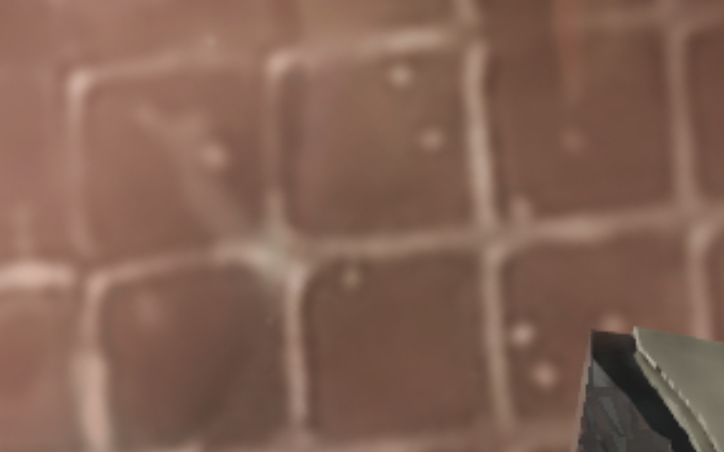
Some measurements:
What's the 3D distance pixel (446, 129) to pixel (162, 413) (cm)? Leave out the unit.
4.6
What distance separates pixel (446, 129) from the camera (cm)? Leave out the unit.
21.8
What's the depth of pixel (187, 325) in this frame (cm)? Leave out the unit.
21.7
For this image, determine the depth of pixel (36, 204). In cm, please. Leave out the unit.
21.7
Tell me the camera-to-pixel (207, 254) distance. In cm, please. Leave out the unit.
21.7
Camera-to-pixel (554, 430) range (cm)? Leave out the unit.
21.8
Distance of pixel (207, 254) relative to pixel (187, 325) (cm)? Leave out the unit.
0.8
